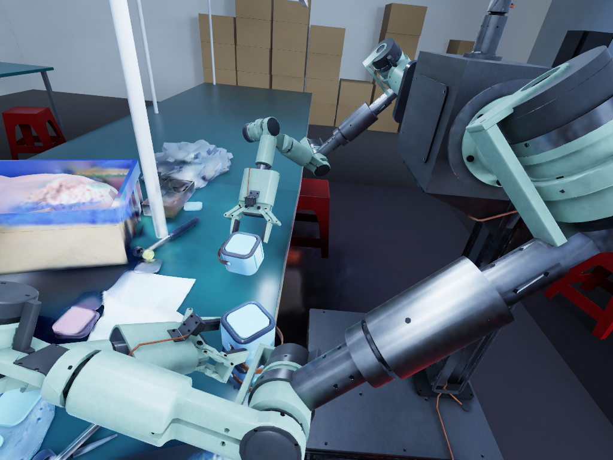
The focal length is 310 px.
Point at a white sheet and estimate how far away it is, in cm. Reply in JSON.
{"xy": [166, 291], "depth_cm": 81.7}
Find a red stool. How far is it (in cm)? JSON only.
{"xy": [313, 197], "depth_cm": 203.7}
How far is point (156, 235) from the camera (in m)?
1.01
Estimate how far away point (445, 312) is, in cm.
28.6
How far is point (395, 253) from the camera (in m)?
2.37
